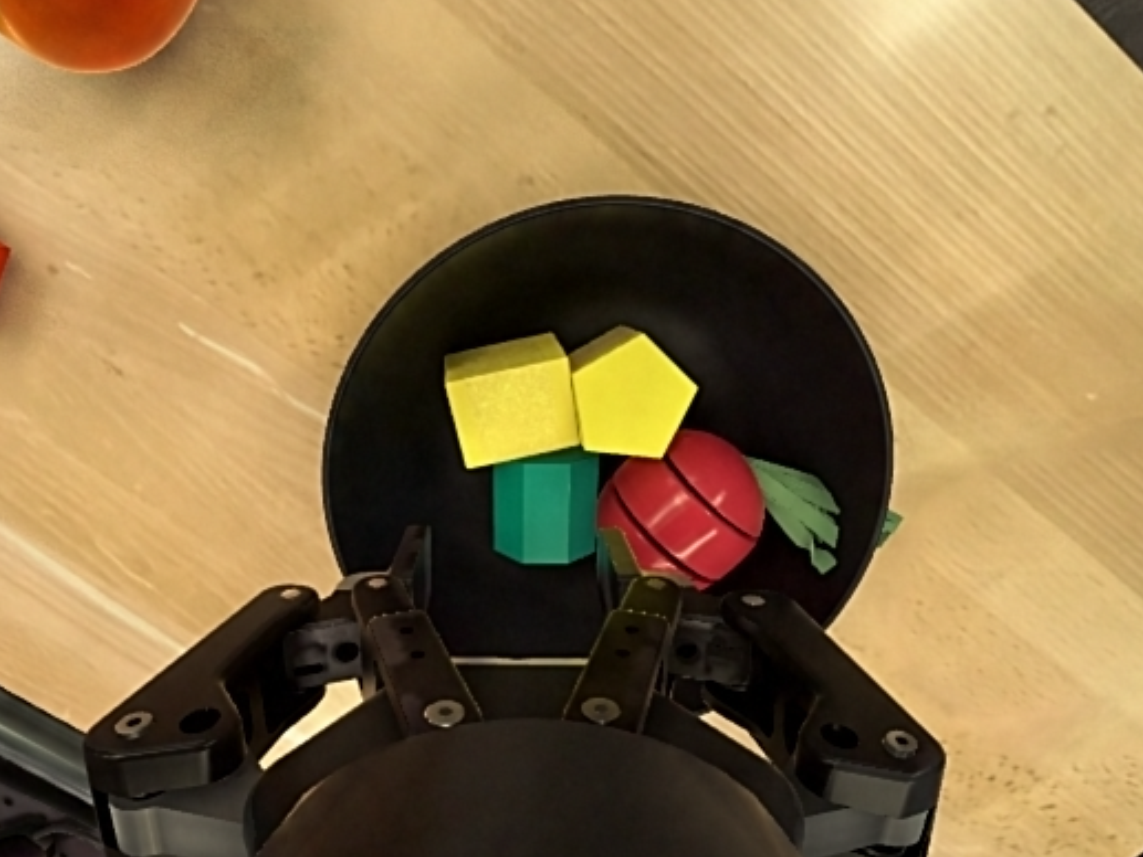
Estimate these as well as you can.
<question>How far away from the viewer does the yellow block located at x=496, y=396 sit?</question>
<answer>Somewhere near 8.8in.</answer>
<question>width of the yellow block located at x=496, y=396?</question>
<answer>Around 1.5in across.</answer>
